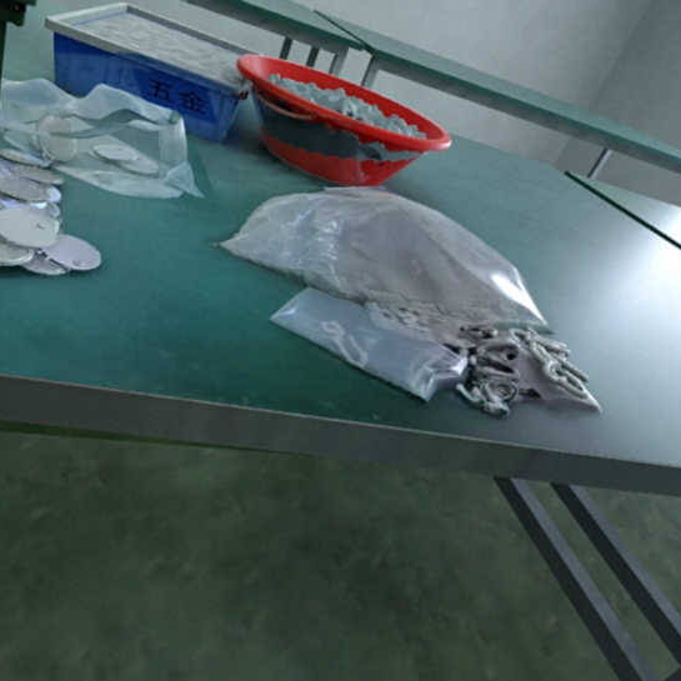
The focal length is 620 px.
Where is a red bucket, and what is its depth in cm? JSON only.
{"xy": [305, 74], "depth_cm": 90.8}
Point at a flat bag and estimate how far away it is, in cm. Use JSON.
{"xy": [426, 375], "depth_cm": 42.9}
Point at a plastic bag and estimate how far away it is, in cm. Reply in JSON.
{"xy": [421, 254], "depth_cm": 54.8}
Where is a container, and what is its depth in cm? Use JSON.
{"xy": [198, 53], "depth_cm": 87.0}
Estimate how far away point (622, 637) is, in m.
1.101
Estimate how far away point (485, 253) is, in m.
0.632
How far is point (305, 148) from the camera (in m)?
0.752
